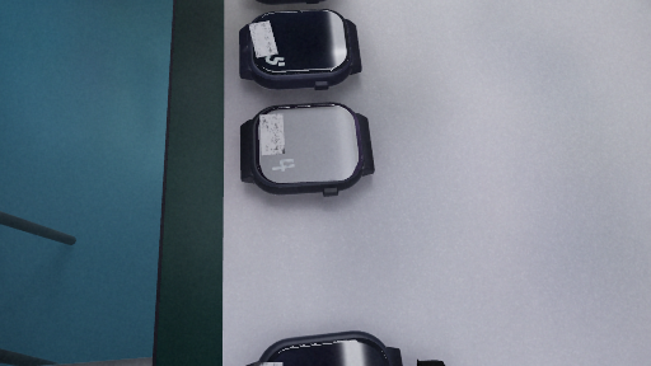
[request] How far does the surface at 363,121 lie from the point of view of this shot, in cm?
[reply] Around 20.7 centimeters.
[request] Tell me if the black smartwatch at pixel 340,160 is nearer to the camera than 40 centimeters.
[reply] yes
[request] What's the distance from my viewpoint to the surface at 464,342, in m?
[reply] It's 0.182 meters away.
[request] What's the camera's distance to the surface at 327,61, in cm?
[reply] Roughly 21.4 centimeters from the viewpoint.
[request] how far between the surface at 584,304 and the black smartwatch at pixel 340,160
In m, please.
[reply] approx 0.113 meters
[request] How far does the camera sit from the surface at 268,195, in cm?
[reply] Roughly 20.3 centimeters.
